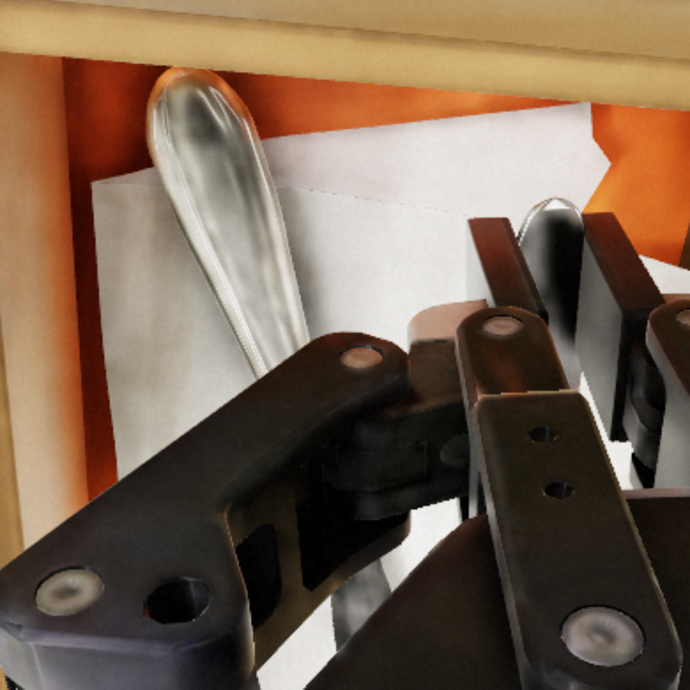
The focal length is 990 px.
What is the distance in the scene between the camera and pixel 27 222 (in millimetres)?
168

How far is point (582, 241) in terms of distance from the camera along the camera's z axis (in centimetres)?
15.7

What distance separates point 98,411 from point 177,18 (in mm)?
114

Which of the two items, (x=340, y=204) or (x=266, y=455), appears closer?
(x=266, y=455)

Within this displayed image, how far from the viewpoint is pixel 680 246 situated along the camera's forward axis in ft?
0.682

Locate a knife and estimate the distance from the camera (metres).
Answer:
[248, 225], 0.191 metres

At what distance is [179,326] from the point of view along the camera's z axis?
20.5 cm

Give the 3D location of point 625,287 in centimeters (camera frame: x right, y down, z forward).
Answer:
(3.9, -0.8, 13.9)

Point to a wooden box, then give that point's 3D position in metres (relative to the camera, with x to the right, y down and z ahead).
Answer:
(386, 13), at (0.006, -0.048, 0.145)

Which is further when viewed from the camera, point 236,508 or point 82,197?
point 82,197

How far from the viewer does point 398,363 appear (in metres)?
0.119

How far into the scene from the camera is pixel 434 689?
7.9 cm

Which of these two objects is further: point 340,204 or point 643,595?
point 340,204

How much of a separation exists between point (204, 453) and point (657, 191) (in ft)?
0.432

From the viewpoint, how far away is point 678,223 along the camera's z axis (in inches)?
8.08

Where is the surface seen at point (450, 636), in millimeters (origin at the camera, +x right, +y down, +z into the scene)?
(9, 25, 84)

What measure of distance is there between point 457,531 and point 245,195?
10.6 centimetres

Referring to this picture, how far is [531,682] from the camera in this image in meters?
0.074

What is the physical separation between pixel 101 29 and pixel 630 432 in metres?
0.090
